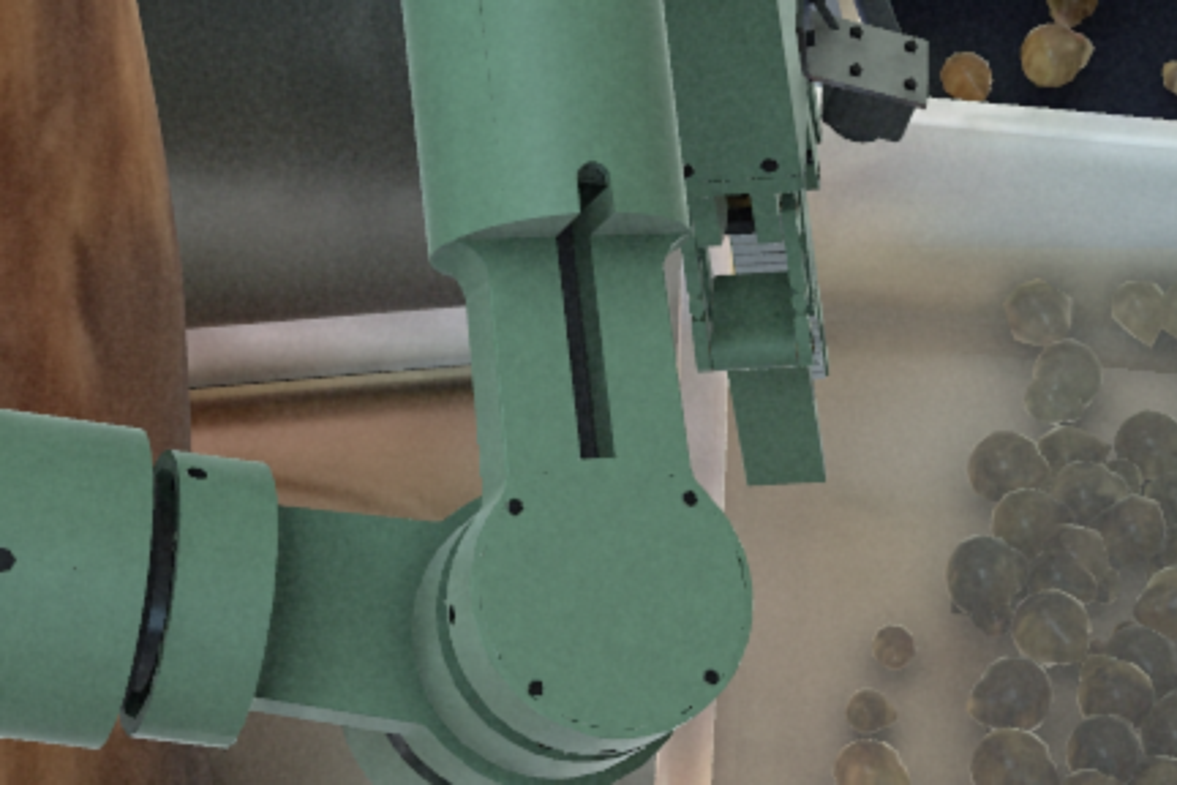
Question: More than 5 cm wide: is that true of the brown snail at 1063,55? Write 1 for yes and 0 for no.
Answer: 0

